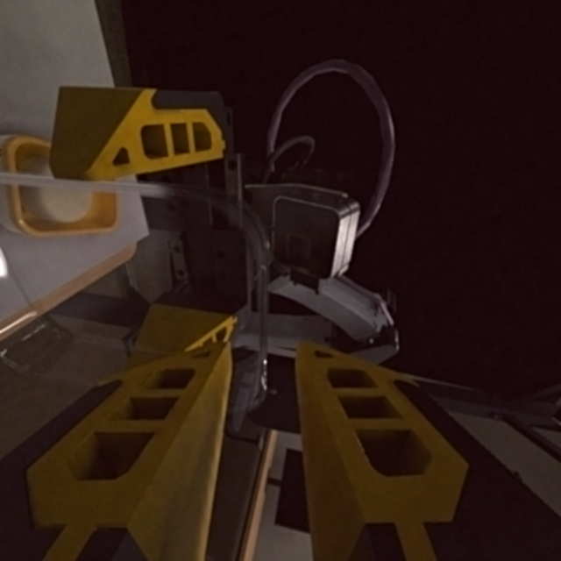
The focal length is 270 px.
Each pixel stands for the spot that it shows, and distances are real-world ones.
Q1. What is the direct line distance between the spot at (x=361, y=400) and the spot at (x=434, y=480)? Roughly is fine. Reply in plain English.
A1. The distance of the spot at (x=361, y=400) from the spot at (x=434, y=480) is about 2 centimeters.

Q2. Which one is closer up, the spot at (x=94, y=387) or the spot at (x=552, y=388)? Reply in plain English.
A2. Weighing the spot at (x=94, y=387) against the spot at (x=552, y=388) for camera distance, the nearer is the spot at (x=94, y=387).

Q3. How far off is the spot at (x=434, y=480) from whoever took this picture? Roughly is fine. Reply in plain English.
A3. From the viewpoint of this photo, the spot at (x=434, y=480) is 4 centimeters away.

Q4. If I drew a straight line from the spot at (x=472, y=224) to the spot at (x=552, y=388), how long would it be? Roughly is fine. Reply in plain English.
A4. A straight line from the spot at (x=472, y=224) to the spot at (x=552, y=388) would be 74 centimeters long.

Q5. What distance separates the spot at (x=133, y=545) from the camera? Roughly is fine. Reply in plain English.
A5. From the viewpoint of this photo, the spot at (x=133, y=545) is 3 centimeters away.

